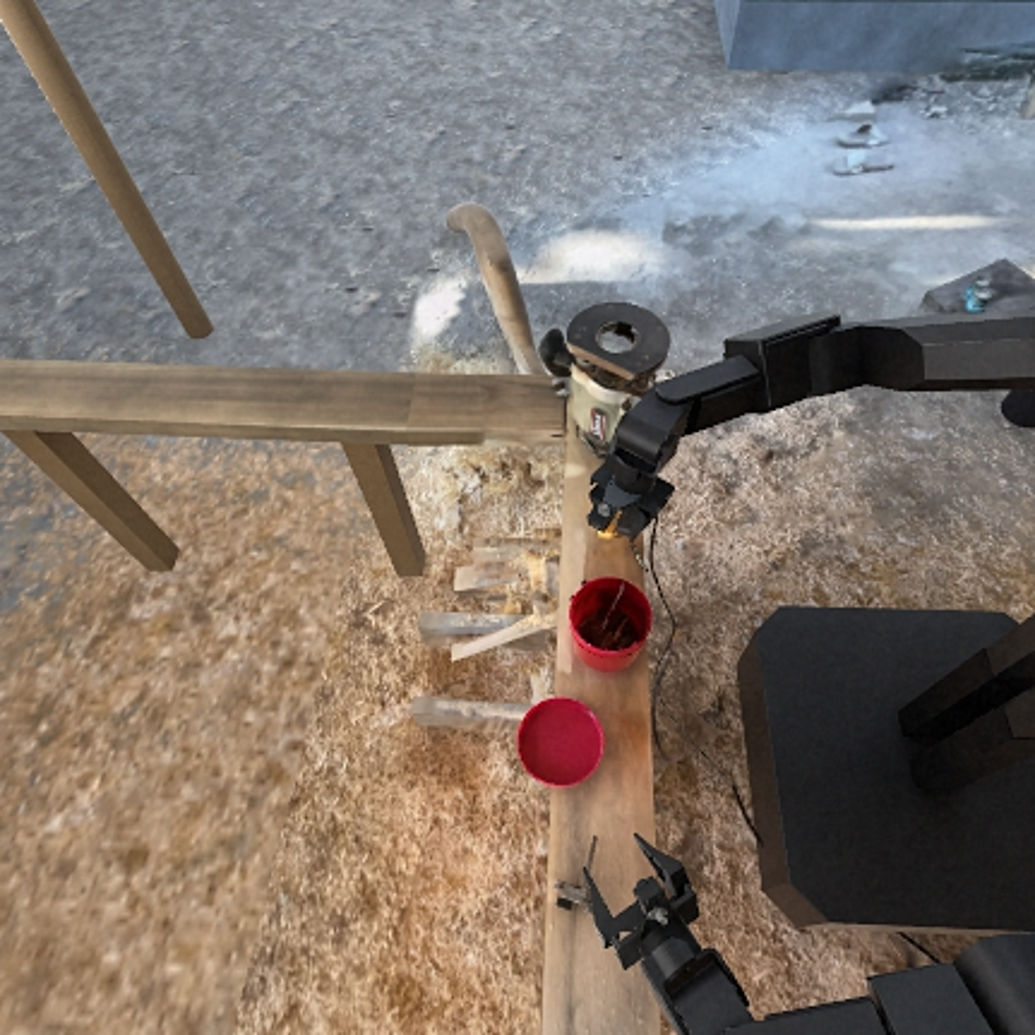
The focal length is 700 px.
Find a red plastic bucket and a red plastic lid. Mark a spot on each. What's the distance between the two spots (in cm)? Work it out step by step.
Red plastic bucket: pixel (603, 596), depth ≈ 105.0 cm
Red plastic lid: pixel (560, 726), depth ≈ 98.5 cm
Offset in the image plane ≈ 18.6 cm
Depth offset = 105.0 - 98.5 = 6.5 cm
Straight-line distance = √(offset in the image plane² + depth offset²) = √(18.6² + 6.5²) = 19.7 cm
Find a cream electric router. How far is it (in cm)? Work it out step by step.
Position in the image: (594, 407)
Edges: (571, 400), (638, 305)
Apparent span = √((638 - 571)² + (400 - 305)²) = 116 px
Physical span ≈ 19.2 cm
Distance from the camera = focal length × physical span / apparent span = 700 × 19.2 / 116 = 115.9 cm
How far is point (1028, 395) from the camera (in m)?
2.055
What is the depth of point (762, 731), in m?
1.456
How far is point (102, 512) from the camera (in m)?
1.677
